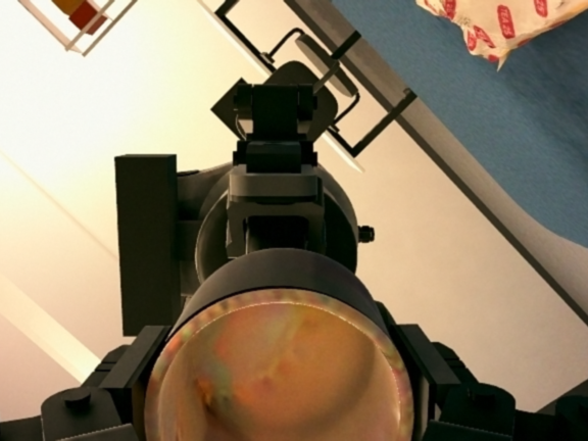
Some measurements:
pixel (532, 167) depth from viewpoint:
23.7 in.
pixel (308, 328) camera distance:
6.1 in.
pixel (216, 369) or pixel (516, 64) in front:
Pixel (216, 369).
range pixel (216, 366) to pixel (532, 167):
20.9 in.
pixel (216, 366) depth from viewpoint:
6.2 in.
